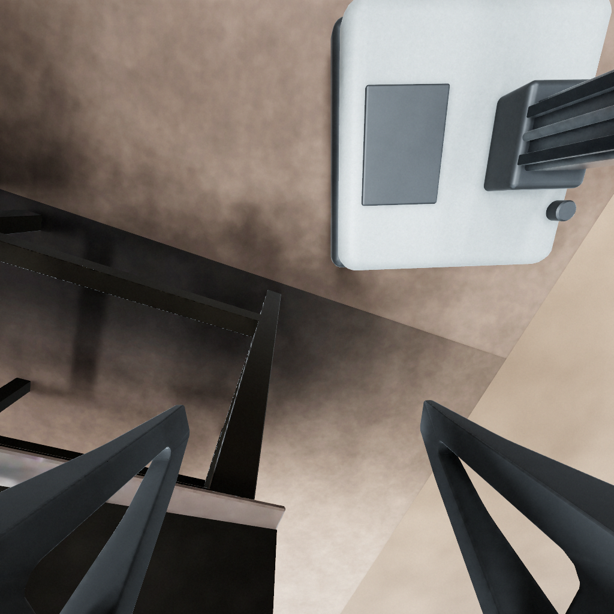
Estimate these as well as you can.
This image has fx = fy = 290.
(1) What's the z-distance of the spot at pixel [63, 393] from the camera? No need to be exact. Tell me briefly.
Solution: Around 91 cm.
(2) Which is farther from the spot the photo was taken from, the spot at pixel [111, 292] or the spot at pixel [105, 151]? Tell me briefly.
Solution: The spot at pixel [105, 151] is further.
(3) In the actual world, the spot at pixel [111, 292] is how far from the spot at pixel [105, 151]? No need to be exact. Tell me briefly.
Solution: They're about 38 cm apart.
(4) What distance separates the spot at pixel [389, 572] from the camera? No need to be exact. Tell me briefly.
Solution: The camera is 128 cm from the spot at pixel [389, 572].
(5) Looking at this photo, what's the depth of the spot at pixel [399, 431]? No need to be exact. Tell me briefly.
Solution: Roughly 102 cm.
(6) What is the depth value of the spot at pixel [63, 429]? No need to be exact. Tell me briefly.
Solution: I'd estimate 95 cm.
